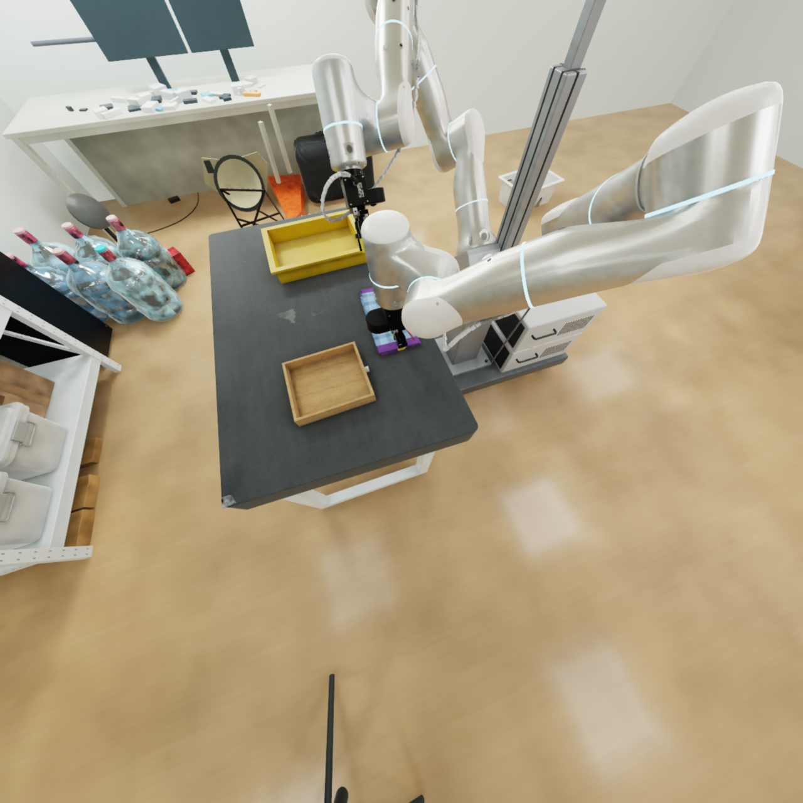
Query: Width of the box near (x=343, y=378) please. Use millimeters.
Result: 248
